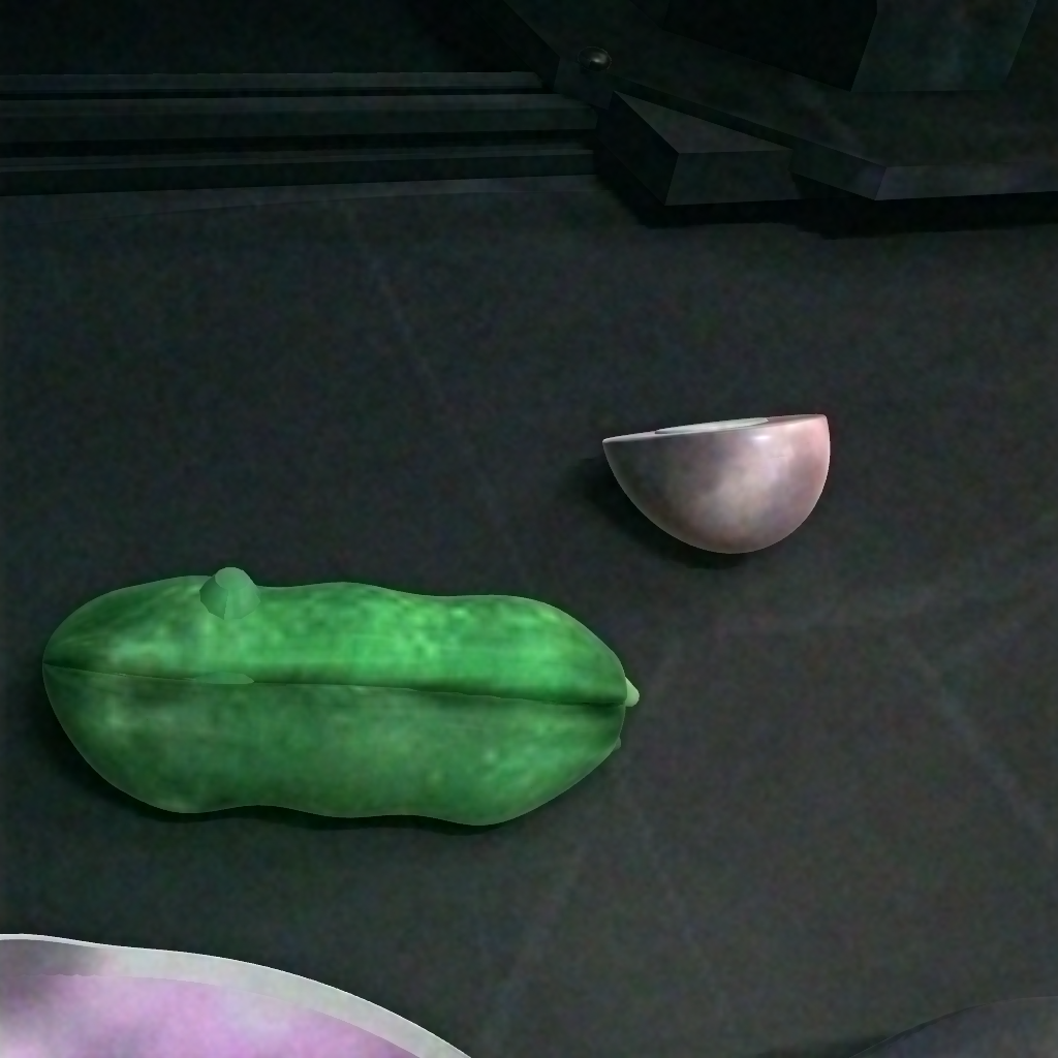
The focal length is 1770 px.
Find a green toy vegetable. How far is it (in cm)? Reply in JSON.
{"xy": [434, 671], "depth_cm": 25.2}
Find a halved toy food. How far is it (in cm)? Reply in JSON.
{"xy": [705, 468], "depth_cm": 30.8}
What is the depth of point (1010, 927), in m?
0.272
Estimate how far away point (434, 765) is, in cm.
24.9
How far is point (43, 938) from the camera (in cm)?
20.4
